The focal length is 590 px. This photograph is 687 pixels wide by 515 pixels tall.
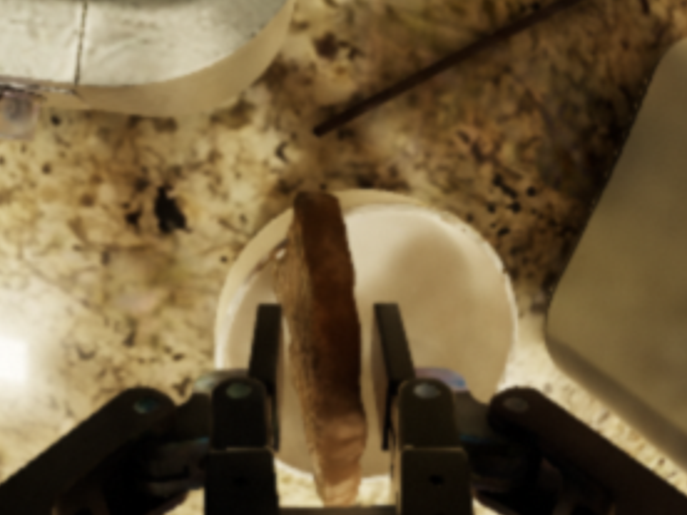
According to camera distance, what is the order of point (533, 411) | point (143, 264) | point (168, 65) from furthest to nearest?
point (143, 264) → point (168, 65) → point (533, 411)

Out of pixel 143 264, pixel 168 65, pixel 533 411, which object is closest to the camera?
pixel 533 411

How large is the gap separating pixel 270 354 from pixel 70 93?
8.8 centimetres

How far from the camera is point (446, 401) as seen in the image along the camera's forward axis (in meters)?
0.117

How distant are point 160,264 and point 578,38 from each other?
20.9 cm

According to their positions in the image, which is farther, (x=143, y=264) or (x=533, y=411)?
(x=143, y=264)

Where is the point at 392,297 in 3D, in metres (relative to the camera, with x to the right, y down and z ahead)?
(0.021, 0.017, 0.249)

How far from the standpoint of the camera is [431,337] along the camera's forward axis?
0.816 feet

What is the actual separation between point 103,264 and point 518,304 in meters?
0.189

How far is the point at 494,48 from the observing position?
0.772ft

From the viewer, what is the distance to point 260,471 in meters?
0.092

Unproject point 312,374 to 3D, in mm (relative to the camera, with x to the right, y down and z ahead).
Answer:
(-8, 29, 144)

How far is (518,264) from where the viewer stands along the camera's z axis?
269mm

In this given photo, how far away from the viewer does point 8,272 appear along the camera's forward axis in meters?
0.213

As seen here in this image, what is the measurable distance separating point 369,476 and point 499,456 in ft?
0.338

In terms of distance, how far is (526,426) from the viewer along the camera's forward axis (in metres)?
0.109

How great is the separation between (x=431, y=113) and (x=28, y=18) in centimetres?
16.2

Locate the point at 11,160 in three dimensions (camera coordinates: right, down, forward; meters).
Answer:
(-0.129, -0.036, 0.201)

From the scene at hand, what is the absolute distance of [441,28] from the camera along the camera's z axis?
0.228 m

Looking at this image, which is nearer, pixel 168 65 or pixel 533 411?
pixel 533 411

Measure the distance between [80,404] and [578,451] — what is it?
211 millimetres

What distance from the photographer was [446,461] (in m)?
0.096
